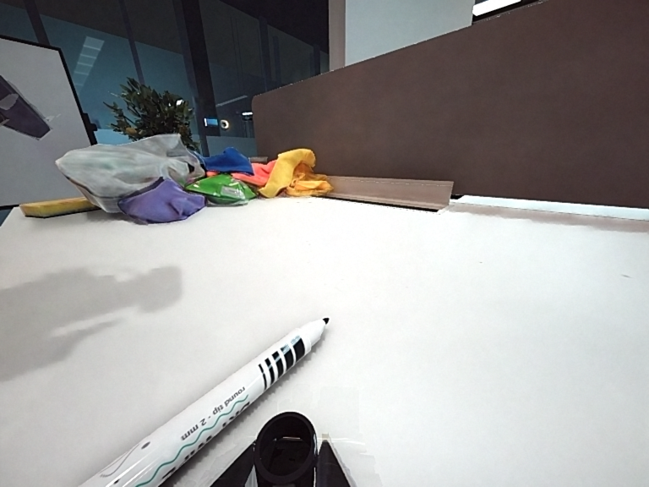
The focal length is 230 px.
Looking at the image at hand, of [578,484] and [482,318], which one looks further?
[482,318]

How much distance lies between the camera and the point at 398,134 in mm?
574

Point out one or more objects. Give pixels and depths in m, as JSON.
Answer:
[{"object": "white bag", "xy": [166, 155], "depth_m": 0.500}, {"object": "yellow bag", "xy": [289, 176], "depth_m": 0.670}, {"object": "sponge", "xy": [60, 205], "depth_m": 0.471}, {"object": "purple cloth", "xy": [174, 203], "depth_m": 0.407}, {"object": "plant", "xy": [160, 104], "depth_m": 0.603}]

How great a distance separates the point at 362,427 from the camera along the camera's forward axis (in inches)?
3.66

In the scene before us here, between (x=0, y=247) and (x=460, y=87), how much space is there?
0.804 m

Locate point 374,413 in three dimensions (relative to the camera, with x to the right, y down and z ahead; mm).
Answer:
(22, 74, 98)

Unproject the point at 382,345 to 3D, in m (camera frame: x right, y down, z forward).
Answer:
(0.034, 0.060, 0.133)

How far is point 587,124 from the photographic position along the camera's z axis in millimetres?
375

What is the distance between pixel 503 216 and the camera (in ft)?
1.351

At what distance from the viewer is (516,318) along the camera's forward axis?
6.04 inches

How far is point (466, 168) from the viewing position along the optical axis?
0.502 metres

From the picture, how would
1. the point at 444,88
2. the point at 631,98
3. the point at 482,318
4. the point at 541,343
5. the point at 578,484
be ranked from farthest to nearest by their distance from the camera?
the point at 444,88 > the point at 631,98 > the point at 482,318 > the point at 541,343 > the point at 578,484

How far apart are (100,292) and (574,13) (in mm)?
724

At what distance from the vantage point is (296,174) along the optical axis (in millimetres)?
693

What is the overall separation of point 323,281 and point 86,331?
166 millimetres

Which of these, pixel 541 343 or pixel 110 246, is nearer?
pixel 541 343

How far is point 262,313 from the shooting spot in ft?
0.535

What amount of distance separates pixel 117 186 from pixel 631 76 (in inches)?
33.20
